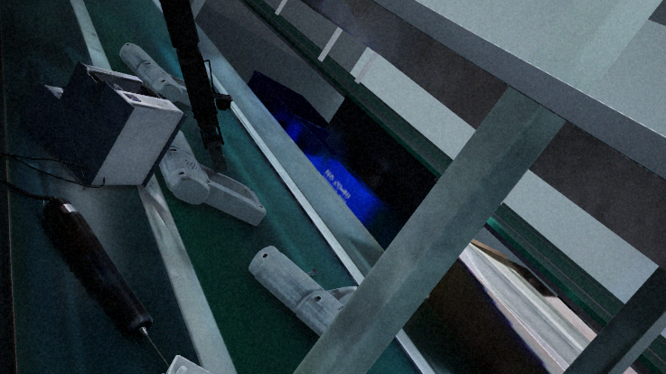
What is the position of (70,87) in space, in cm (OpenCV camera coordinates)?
(-39.2, -14.9, 88.3)

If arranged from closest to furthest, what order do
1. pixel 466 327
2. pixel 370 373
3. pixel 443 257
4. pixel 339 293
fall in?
pixel 443 257, pixel 370 373, pixel 339 293, pixel 466 327

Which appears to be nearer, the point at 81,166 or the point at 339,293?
the point at 81,166

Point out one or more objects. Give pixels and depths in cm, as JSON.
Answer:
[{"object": "grey-green post", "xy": [351, 358], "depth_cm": 54.3}, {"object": "black electric screwdriver", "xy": [94, 261], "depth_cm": 68.7}, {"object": "black screwdriver cable", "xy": [9, 184], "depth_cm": 75.7}, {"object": "screw feeder", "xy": [91, 143], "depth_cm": 86.7}]

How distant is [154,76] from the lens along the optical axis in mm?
1460

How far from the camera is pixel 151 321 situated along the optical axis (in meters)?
0.664

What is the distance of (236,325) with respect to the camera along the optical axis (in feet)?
2.660

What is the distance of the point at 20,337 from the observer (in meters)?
0.567

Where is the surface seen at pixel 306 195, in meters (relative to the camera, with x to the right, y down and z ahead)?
(-0.067, 0.022, 1.521)

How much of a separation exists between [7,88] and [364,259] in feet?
2.604

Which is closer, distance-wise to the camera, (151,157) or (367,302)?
(367,302)

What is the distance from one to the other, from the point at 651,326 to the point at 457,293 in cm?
58.0

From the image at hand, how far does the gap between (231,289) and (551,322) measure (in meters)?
0.814

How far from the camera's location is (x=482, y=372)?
120.1 centimetres

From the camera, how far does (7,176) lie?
784 mm

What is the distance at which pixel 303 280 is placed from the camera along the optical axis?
3.060ft

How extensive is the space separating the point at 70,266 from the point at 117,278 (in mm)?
69

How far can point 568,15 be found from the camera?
47.6 centimetres
